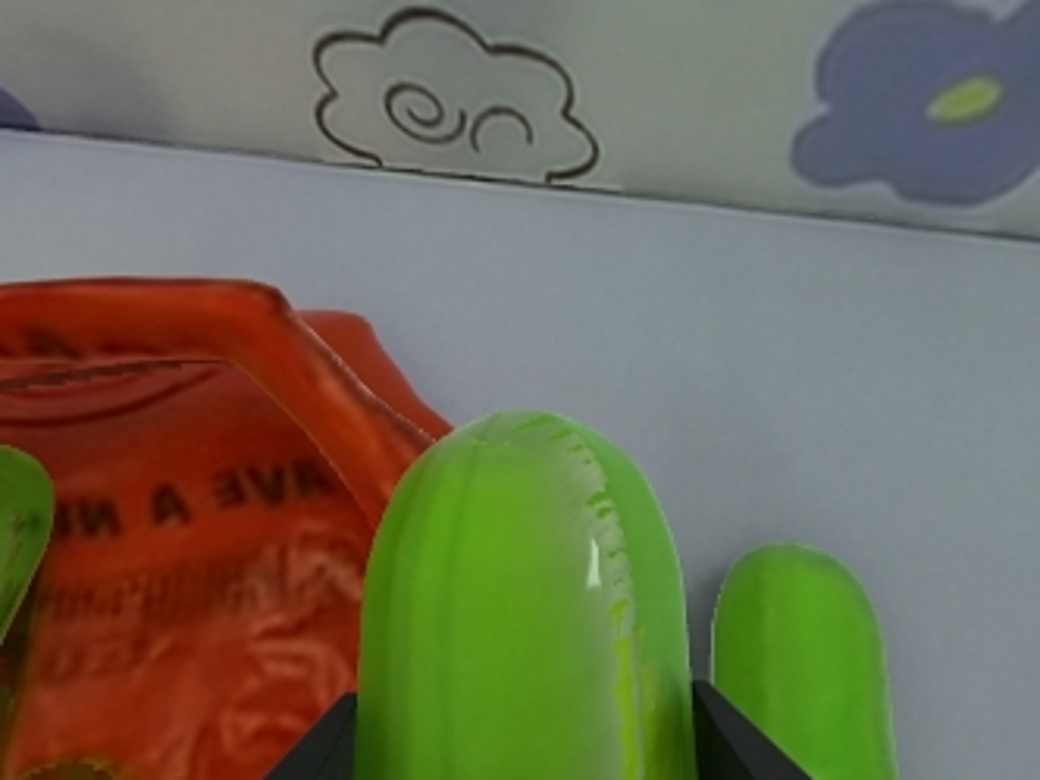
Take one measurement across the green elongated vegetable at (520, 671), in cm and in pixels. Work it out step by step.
Physical size ~ 4.6 cm
Edges: (357, 671), (689, 671)
Size in the image = 689 - 357 = 332 px
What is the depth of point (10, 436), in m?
0.25
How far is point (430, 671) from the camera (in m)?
0.09
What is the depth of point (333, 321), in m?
0.22
